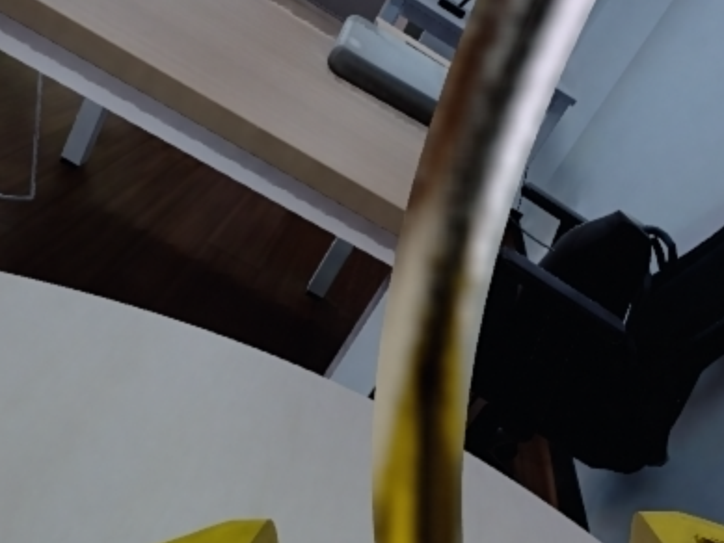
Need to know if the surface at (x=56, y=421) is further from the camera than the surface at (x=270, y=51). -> nope
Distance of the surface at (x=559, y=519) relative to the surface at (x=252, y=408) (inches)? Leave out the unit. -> 8.3
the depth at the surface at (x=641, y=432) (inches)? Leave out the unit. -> 51.4
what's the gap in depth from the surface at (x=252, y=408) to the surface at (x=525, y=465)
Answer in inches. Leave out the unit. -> 61.4
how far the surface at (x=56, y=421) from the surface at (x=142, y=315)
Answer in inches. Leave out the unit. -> 3.9
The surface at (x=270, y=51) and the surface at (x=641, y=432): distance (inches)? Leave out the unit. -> 35.2
